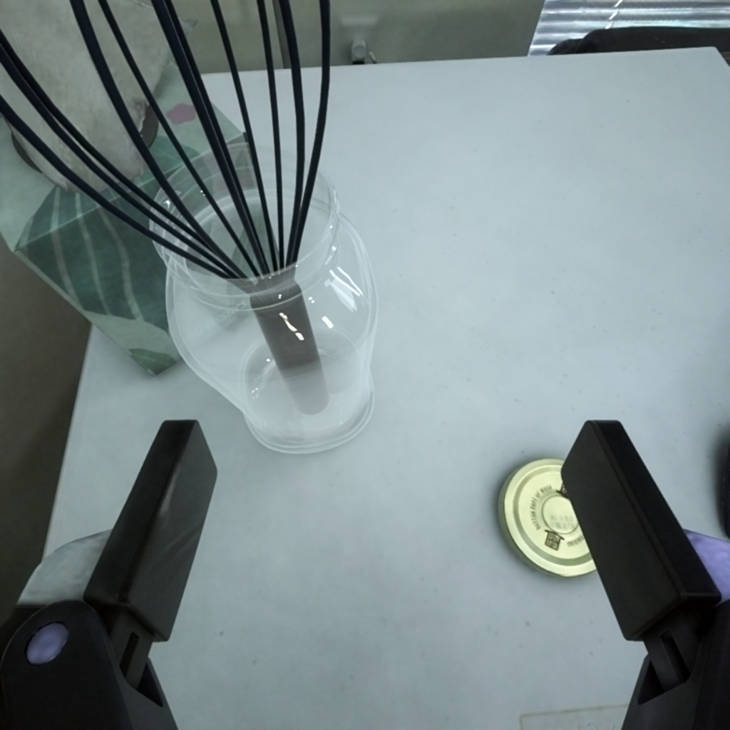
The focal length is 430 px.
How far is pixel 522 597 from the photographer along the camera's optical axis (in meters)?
0.24

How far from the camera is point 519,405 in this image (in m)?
0.29

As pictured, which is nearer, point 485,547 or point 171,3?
point 171,3

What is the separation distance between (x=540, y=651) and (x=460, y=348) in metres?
0.18

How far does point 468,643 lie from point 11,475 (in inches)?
20.91

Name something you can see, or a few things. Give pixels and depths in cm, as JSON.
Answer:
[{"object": "dark whisk", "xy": [45, 103], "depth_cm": 9.1}]

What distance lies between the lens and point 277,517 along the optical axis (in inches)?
10.14

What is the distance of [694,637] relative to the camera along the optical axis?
6.5 centimetres

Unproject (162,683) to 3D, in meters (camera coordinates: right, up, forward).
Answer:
(-0.106, -0.167, 0.224)

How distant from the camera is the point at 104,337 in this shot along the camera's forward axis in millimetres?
309

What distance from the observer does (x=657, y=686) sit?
73 millimetres

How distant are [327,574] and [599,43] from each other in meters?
0.99

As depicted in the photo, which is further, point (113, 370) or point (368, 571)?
point (113, 370)

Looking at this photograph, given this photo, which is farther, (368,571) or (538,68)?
(538,68)

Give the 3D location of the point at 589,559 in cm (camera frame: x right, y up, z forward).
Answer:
(12.5, -10.8, 23.6)

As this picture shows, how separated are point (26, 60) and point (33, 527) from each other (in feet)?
1.80

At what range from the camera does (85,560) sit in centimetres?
7.3

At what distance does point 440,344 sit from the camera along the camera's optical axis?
30.5cm
